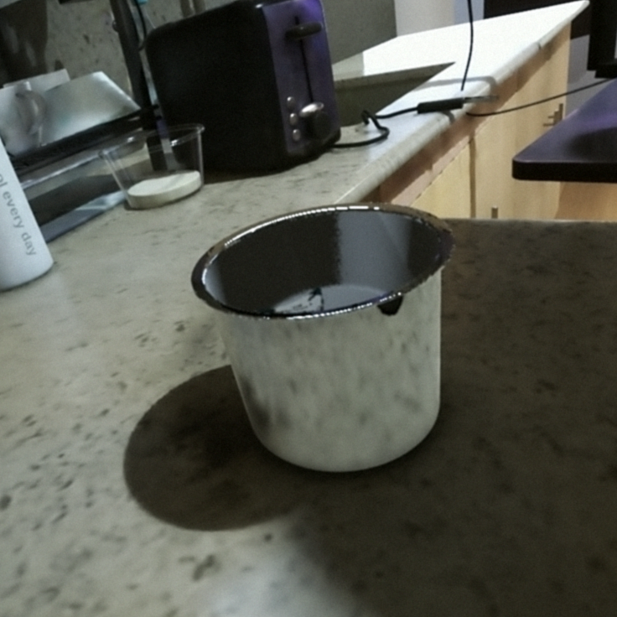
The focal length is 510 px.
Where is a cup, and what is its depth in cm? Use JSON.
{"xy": [348, 341], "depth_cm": 16.8}
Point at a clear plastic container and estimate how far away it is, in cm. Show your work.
Pixel: (168, 173)
Endpoints: (115, 180), (201, 156)
Apparent size = √((201 - 115)² + (180 - 156)²) = 89 px
Physical size ≈ 10.7 cm
Distance = focal length × physical size / apparent size = 510 × 10.7 / 89 = 61.3 cm
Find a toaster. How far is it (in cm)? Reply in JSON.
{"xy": [230, 88], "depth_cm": 59.9}
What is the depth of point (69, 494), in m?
0.226
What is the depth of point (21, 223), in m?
0.464
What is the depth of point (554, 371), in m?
0.225
